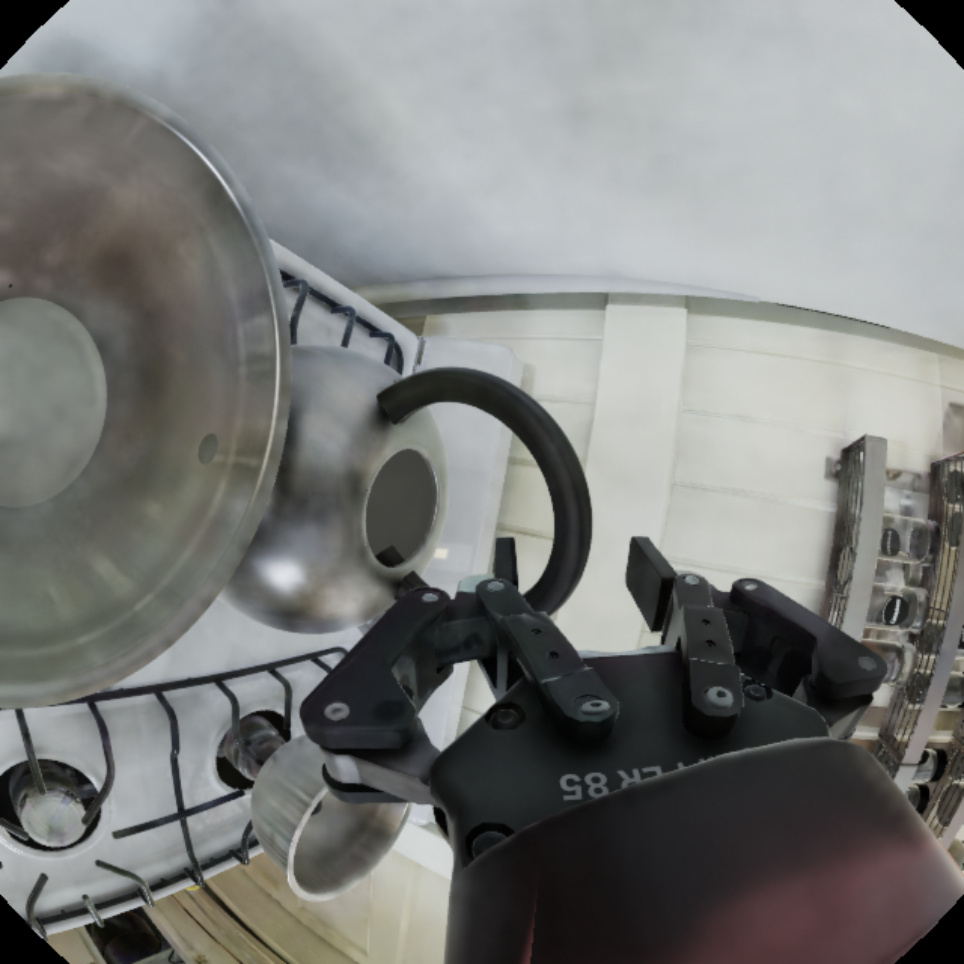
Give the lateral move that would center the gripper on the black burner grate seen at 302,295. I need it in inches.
6.9 inches left.
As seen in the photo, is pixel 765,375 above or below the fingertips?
Above.
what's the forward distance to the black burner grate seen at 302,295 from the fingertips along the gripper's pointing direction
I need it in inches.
6.2 inches.
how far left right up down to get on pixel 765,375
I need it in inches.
11.0 inches right, 3.1 inches up.
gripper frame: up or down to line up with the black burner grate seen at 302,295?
Up.
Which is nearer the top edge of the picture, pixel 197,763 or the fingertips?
The fingertips.
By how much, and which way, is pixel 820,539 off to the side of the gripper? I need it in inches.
12.7 inches right.
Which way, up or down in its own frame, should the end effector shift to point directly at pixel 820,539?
Down.
